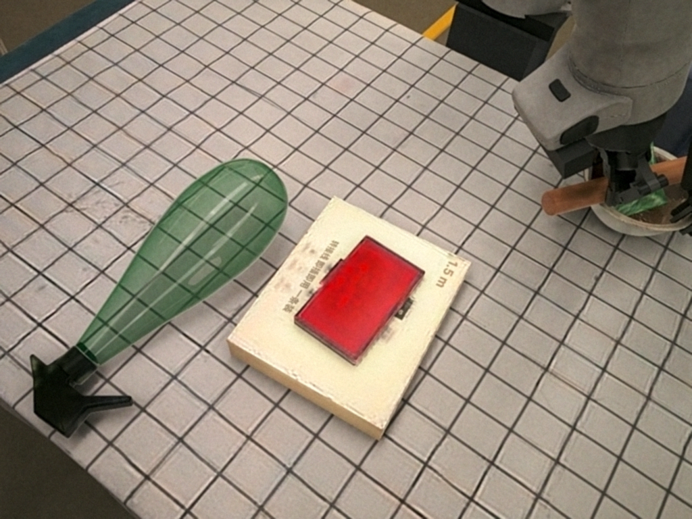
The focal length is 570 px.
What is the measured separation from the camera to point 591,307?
2.039 feet

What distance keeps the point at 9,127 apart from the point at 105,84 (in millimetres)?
128

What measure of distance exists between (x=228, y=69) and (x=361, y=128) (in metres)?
0.206

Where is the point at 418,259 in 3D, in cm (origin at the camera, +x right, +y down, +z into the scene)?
(7.5, 0.0, 59.6)

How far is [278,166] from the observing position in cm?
69.8

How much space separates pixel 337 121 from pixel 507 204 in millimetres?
240

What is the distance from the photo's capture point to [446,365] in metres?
0.575

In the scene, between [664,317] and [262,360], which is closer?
[262,360]

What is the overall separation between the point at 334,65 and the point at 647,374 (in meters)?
0.551

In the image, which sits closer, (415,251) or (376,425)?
(376,425)

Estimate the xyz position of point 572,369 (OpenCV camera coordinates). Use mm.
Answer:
(229, 112, 581)

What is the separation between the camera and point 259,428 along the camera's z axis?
530 millimetres

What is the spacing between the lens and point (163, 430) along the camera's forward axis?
0.523 metres

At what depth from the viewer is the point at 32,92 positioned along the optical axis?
2.419 ft

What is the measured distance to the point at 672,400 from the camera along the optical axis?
570 millimetres

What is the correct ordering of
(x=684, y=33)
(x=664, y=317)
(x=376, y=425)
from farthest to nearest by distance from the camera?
1. (x=664, y=317)
2. (x=376, y=425)
3. (x=684, y=33)

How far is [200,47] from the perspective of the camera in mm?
804
